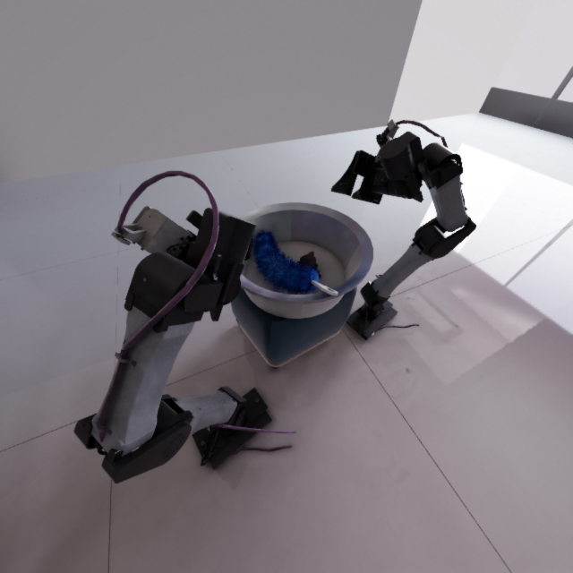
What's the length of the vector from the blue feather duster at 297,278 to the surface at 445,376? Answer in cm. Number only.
65
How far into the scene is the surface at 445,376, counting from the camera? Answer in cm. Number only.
80
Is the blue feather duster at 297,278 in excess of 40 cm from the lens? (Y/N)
Y
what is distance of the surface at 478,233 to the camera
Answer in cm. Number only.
133
